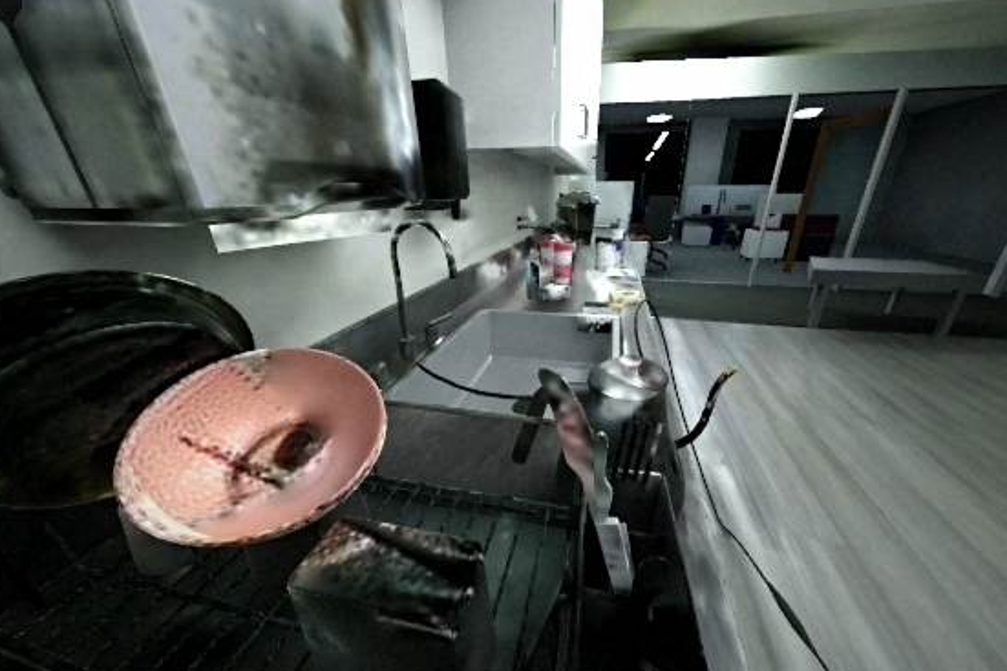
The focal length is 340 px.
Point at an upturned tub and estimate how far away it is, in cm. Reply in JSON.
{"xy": [388, 580], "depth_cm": 17.8}
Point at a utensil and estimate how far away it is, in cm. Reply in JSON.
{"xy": [551, 381], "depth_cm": 17.6}
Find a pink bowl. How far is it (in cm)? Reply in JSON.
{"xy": [271, 472], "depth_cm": 26.8}
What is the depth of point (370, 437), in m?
0.28
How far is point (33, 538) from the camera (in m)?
0.29
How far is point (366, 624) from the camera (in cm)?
17.3
